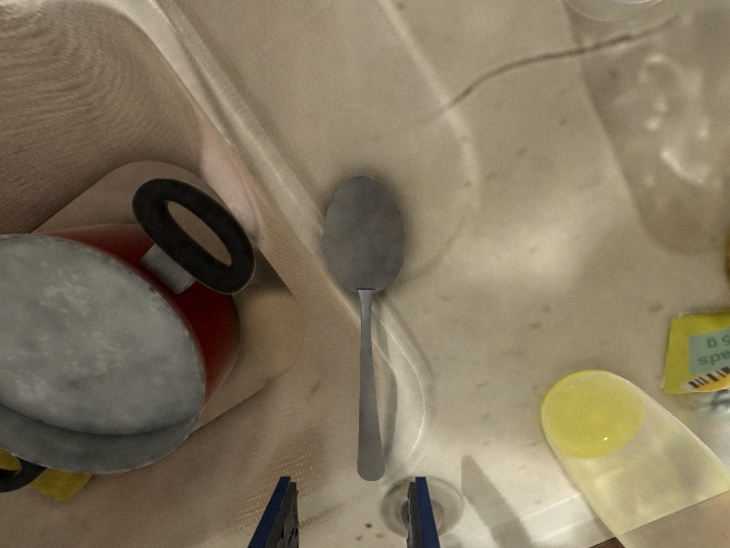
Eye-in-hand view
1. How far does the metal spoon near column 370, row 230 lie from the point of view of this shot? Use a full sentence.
In this image, the depth of the metal spoon near column 370, row 230 is roughly 15.9 cm.
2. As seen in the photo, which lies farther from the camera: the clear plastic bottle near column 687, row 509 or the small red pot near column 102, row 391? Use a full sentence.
As for the clear plastic bottle near column 687, row 509 and the small red pot near column 102, row 391, the farther away is the small red pot.
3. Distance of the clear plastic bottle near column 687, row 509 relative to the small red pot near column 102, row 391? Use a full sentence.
The distance from the small red pot near column 102, row 391 to the clear plastic bottle near column 687, row 509 is 36.0 cm.
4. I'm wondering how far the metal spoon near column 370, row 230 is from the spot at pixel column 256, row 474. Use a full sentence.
As the crow flies, the spot at pixel column 256, row 474 to the metal spoon near column 370, row 230 is 22.4 cm.
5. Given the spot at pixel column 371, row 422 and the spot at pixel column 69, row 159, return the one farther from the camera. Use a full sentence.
Of the two, the spot at pixel column 371, row 422 and the spot at pixel column 69, row 159, the farther is the spot at pixel column 69, row 159.
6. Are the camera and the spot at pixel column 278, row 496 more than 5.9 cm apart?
yep
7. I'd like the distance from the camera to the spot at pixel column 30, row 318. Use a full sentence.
Seen from the camera, the spot at pixel column 30, row 318 lies at a depth of 23.7 cm.
